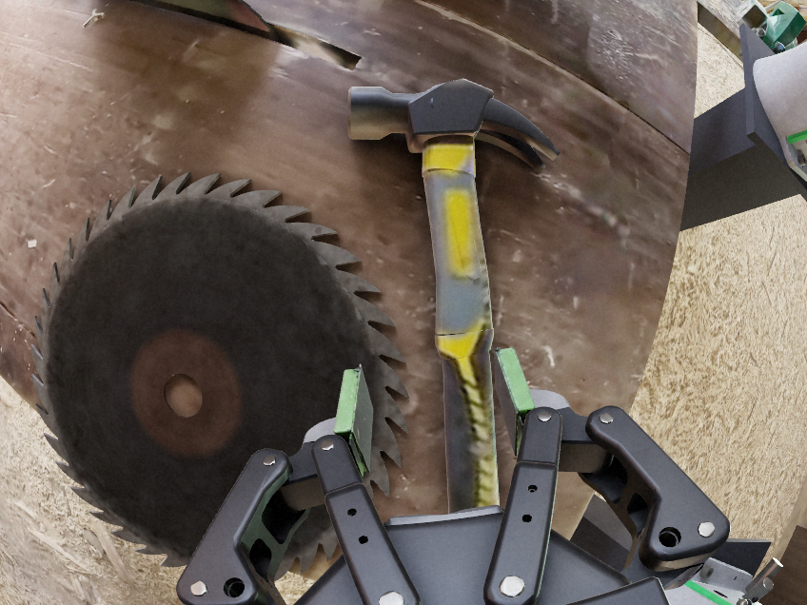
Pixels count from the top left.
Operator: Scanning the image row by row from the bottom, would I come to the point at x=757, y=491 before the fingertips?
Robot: yes
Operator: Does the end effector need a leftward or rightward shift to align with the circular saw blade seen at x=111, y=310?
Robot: left
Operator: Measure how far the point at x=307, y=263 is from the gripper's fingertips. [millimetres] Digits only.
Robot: 105
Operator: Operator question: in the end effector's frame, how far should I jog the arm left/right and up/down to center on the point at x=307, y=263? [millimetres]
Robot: left: 66 / up: 19
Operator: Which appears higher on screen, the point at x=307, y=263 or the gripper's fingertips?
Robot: the point at x=307, y=263
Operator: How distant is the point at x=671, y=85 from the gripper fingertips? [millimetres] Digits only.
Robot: 349
